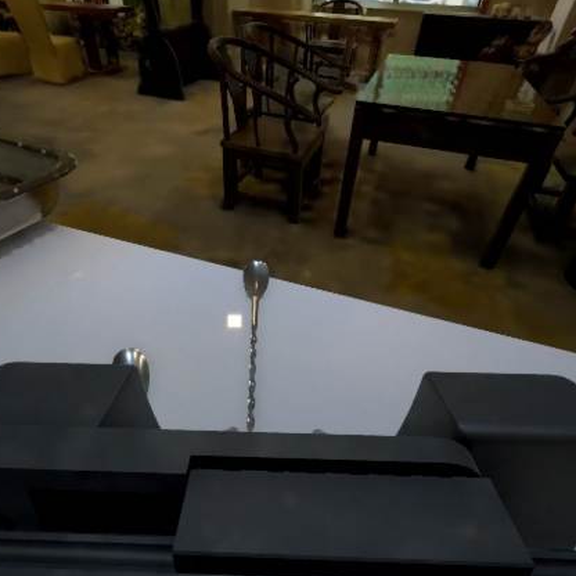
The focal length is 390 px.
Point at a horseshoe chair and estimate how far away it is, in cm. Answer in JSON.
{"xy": [290, 130], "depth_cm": 196.0}
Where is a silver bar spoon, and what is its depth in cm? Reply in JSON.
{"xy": [259, 284], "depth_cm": 28.4}
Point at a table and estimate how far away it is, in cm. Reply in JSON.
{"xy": [477, 121], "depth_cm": 168.7}
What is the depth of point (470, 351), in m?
0.243
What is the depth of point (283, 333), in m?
0.248
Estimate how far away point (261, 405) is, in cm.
20.7
